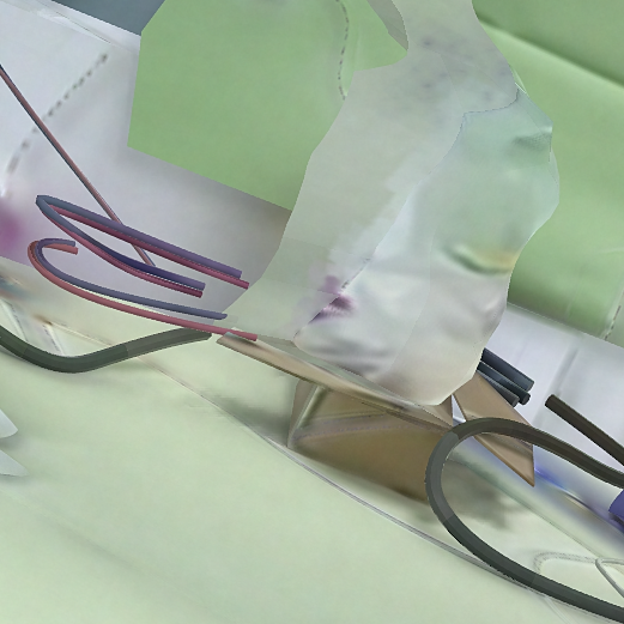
Question: Say the depth of the open cardboard box at [363, 449].
Answer: The camera is 131 cm from the open cardboard box at [363, 449].

Question: How far does the surface at [472, 386] lie from the point of view of this shot?
Answer: The surface at [472, 386] sits about 138 cm away.

Question: What depth would a depth sensor at the camera report for the surface at [224, 458]?
Answer: Looks like 124 cm.

